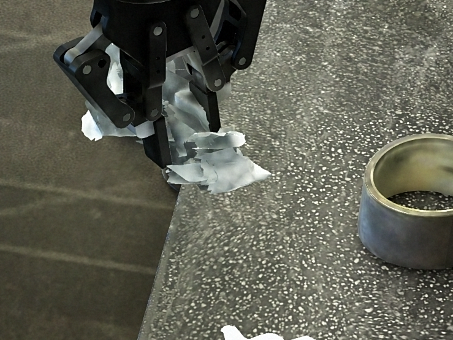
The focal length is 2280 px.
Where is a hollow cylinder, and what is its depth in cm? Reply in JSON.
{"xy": [413, 161], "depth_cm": 149.8}
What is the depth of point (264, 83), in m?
1.598
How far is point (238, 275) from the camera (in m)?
1.460
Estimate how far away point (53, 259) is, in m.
2.668
